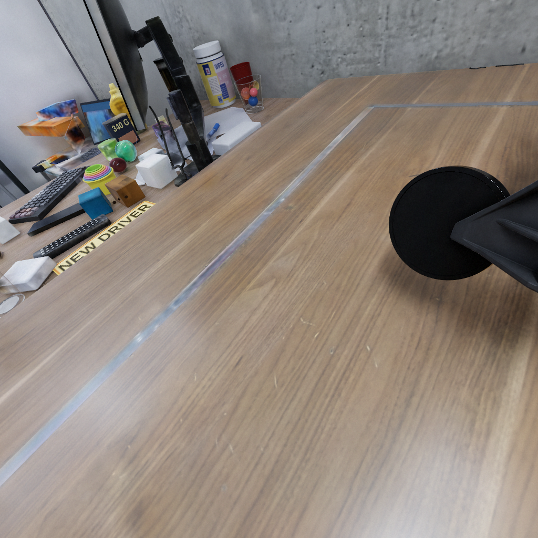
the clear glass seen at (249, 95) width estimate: 7.7 centimetres
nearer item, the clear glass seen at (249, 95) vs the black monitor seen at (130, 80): the black monitor
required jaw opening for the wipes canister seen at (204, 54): 11.2 centimetres
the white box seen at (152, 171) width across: 8.9 centimetres
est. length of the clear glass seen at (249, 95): 13.3 centimetres
